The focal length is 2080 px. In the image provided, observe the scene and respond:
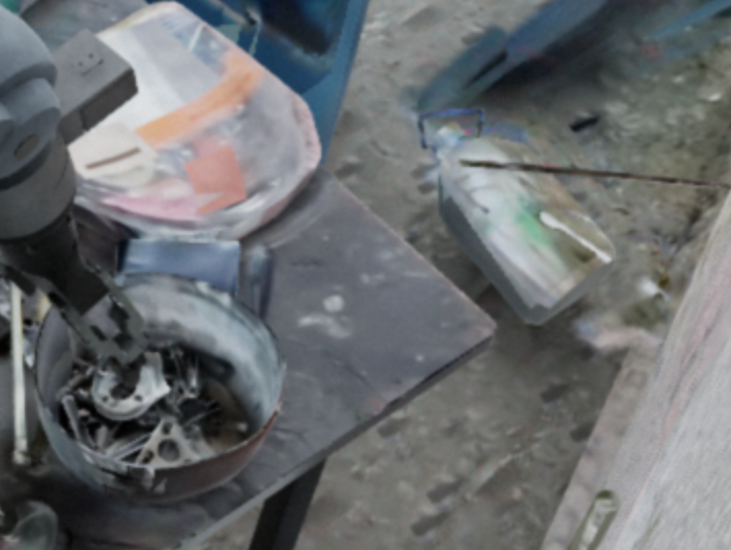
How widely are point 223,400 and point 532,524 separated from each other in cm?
101.5

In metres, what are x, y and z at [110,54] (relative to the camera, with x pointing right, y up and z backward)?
(-0.149, 0.128, -1.209)

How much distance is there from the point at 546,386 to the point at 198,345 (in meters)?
1.12

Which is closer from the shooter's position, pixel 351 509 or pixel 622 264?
pixel 351 509

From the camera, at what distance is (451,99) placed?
2.94 metres

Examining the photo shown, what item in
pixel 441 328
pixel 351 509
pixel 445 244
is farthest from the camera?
pixel 445 244

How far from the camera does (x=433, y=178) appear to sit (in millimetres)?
2839

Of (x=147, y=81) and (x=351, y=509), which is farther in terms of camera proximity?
(x=351, y=509)

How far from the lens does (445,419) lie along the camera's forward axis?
259.2cm

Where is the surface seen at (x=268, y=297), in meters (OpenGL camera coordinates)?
(-0.077, -0.018, -1.661)

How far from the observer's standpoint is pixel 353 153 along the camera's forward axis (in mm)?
2841

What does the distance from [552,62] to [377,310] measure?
1.44m

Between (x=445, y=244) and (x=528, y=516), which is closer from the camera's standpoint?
(x=528, y=516)

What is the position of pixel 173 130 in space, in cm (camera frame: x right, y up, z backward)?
(-15.9, 12.0, -173.1)

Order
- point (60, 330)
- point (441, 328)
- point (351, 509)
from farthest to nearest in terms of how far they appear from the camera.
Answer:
point (351, 509) → point (441, 328) → point (60, 330)

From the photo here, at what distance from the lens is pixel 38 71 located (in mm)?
1118

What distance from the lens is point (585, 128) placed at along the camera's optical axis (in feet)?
9.72

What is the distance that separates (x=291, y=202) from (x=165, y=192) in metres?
0.11

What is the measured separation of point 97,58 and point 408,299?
0.53 m

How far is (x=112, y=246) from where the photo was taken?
1671 mm

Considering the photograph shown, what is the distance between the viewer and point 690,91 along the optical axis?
3067mm

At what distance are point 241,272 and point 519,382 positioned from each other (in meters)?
1.03

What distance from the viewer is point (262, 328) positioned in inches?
60.95
